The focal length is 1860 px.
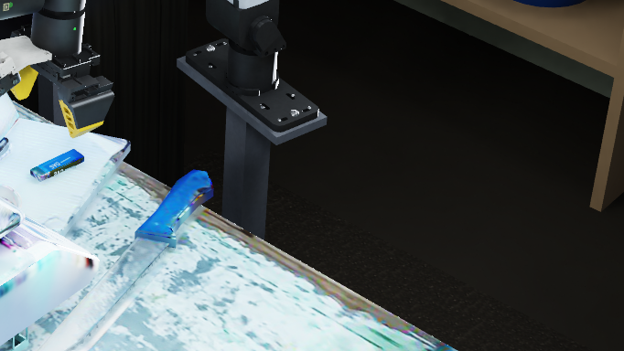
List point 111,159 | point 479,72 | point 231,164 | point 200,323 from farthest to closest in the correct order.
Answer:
point 479,72 > point 231,164 > point 111,159 > point 200,323

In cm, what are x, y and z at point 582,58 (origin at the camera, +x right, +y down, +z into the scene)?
(49.3, -21.4, 337.3)

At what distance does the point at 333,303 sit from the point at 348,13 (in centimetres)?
203.0

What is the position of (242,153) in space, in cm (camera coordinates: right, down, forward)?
(-9.0, -2.9, 239.4)

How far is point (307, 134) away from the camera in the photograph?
11.985 feet

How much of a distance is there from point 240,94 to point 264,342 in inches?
17.07

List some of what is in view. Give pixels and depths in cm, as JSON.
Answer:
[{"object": "blue lighter", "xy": [53, 164], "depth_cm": 219.5}, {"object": "knife", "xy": [166, 218], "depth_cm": 213.8}]

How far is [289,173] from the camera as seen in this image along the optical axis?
11.638 ft

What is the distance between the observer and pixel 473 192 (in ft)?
11.60

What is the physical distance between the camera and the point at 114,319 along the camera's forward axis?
201.9 centimetres

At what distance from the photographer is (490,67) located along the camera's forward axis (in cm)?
389.3

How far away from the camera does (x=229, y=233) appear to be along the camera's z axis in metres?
2.15

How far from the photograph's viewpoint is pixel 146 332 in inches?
78.94

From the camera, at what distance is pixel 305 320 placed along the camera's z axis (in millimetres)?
2037

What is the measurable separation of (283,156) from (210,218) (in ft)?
4.66

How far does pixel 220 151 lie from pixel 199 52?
1189 mm

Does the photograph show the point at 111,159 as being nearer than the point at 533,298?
Yes

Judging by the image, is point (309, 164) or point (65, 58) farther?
point (309, 164)
